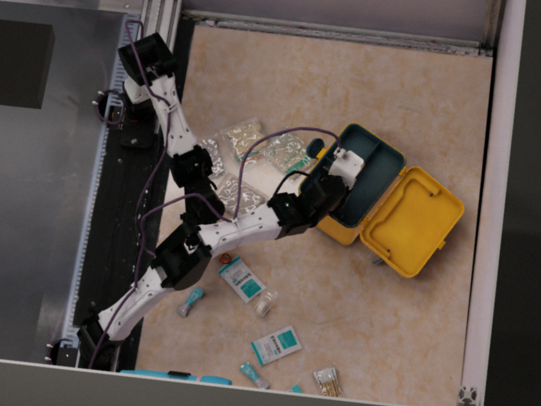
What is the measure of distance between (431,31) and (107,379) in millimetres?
1647

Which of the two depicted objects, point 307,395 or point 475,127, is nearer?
point 307,395

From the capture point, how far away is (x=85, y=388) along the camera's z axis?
332.6cm

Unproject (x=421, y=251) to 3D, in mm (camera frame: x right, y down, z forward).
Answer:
(331, 107, 4269)

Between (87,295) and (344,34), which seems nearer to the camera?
(87,295)

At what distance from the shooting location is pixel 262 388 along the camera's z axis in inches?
165.12

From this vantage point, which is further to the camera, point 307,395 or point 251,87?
point 251,87

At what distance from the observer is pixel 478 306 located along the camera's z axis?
381.7 cm

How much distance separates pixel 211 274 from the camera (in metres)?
4.314

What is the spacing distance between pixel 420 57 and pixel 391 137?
21.8 cm

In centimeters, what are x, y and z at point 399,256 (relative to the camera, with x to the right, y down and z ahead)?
(28.1, 11.8, 425.4)

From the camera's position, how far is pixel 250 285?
169.16 inches

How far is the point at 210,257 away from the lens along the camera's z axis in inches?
154.42

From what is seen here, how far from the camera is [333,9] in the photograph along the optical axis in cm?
456.8

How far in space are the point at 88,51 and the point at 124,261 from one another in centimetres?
54.2

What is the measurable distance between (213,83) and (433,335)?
794 mm

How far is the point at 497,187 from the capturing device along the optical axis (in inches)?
143.21

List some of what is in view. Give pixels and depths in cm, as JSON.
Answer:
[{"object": "small teal packet", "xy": [247, 367], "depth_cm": 421.4}, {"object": "yellow medicine kit box", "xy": [396, 231], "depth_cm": 426.7}]
